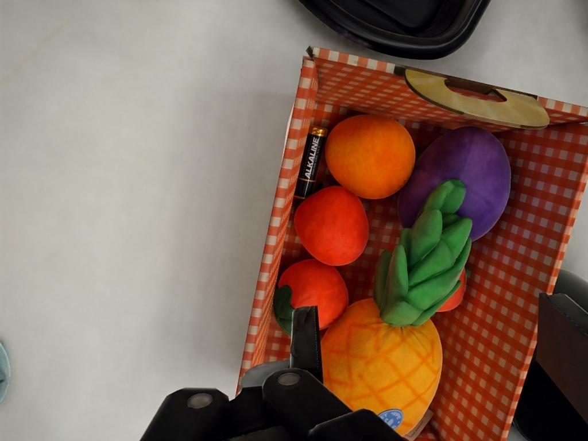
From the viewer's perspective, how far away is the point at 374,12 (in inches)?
14.21

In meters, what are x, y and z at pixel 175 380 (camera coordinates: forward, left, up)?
(0.426, 0.089, -0.120)

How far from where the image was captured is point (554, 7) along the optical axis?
40.5cm

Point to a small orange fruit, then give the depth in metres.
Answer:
(381,166), 0.352 metres

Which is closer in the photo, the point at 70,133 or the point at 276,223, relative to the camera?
the point at 276,223

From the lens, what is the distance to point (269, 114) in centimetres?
38.9

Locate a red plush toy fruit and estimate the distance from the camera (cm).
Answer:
(341, 229), 35.6 cm

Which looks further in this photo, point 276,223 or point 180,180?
point 180,180

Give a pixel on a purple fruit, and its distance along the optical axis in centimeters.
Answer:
(467,184), 34.5 centimeters

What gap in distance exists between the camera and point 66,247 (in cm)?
38.7

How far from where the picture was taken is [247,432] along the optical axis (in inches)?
4.49

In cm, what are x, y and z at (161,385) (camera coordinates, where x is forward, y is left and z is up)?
(42.4, 9.9, -12.3)

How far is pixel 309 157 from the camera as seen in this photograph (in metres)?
0.38

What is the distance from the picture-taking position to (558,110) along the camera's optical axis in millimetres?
318

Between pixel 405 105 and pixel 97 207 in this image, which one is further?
pixel 97 207

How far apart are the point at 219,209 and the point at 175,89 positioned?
3.41 inches

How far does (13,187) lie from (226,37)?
0.560ft

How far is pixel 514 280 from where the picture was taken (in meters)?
0.37

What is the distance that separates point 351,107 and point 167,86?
4.80 inches

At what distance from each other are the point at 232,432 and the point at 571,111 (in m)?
0.28
